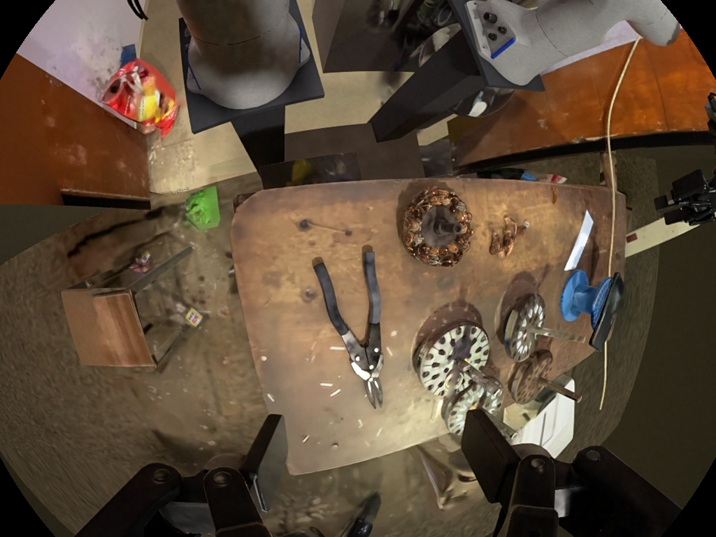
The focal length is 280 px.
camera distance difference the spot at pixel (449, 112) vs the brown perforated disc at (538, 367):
543 mm.
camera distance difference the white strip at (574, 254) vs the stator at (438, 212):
147 mm.
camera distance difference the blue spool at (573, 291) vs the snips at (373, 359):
122 mm.
